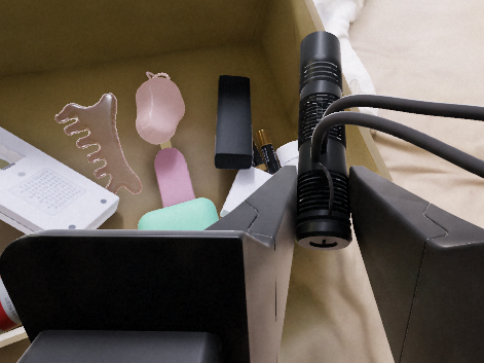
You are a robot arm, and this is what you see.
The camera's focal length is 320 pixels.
Nearer to the end effector: the black gold battery at pixel (x=271, y=170) or the black rectangular box at pixel (x=235, y=153)? The black rectangular box.
In the end effector frame, what up/down move lines me up with the pink rounded bar at pixel (x=179, y=192)? Down: 7 centimetres.
I want to know the distance between the gripper fingertips and the pink massage comb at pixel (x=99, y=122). About 20 centimetres.
Is it a move to the right to line the TCP up with the pink rounded bar at pixel (x=179, y=192)? True or false? False.
How far does the hand have to reach forward to get level with the pink rounded bar at pixel (x=179, y=192)? About 11 centimetres.
